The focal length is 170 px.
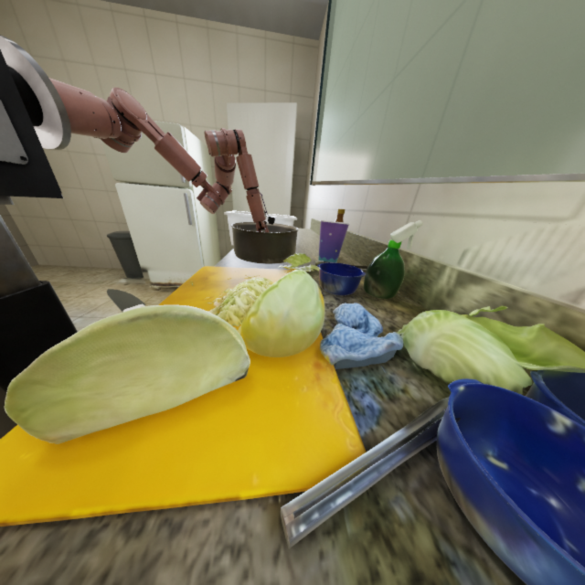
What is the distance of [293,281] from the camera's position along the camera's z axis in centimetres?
22.3

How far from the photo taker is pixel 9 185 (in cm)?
30.3

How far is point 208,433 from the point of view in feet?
0.495

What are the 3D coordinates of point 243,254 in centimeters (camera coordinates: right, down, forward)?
(-16.9, -13.1, 60.5)

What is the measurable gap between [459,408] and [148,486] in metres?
0.258

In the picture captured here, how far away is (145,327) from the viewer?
0.130 meters

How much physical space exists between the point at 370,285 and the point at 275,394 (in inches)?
13.63

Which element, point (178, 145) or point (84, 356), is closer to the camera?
point (84, 356)

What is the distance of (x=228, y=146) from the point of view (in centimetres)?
48.5

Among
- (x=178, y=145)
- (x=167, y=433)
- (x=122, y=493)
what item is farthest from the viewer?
(x=178, y=145)

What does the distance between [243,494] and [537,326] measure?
348 millimetres

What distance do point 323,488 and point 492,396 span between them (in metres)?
0.166

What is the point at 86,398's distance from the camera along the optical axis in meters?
0.130

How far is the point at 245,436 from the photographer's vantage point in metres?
0.151

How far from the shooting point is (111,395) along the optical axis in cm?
13.6

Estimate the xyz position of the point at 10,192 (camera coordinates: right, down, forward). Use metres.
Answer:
(-0.491, -0.174, 0.304)

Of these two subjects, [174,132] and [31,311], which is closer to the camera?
[31,311]
